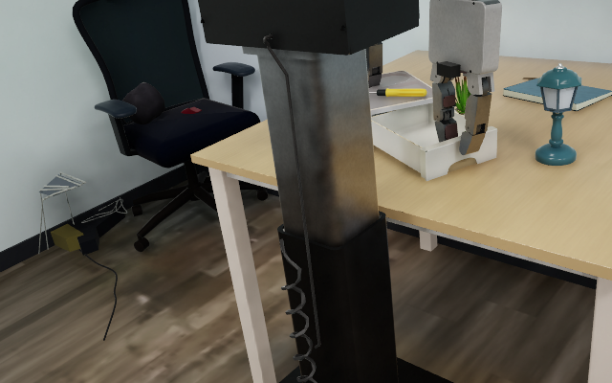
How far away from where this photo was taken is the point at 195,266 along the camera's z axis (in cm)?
252.2

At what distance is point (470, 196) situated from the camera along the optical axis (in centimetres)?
115.4

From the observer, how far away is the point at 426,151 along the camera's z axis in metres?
1.21

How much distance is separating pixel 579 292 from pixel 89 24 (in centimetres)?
212.3

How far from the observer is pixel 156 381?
6.348 feet

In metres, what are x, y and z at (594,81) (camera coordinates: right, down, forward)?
(0.756, -0.287, 1.641)

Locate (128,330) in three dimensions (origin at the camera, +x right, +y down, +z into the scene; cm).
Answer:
(-62.1, 48.7, 218.9)

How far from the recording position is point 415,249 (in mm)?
2431

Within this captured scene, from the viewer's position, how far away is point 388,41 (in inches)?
88.06

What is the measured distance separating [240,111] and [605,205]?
6.019 feet

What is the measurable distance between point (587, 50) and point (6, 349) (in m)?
2.12

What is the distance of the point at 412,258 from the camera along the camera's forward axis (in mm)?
2379

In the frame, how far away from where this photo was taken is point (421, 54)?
2115 millimetres

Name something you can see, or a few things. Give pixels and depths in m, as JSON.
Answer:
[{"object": "yellow handled screwdriver", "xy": [387, 93], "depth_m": 1.473}, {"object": "teal lamp", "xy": [560, 78], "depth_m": 1.158}]

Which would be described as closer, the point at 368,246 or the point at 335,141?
the point at 335,141

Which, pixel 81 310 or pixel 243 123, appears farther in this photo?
pixel 243 123

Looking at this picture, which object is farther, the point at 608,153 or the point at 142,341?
the point at 142,341

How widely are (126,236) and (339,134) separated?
6.887 feet
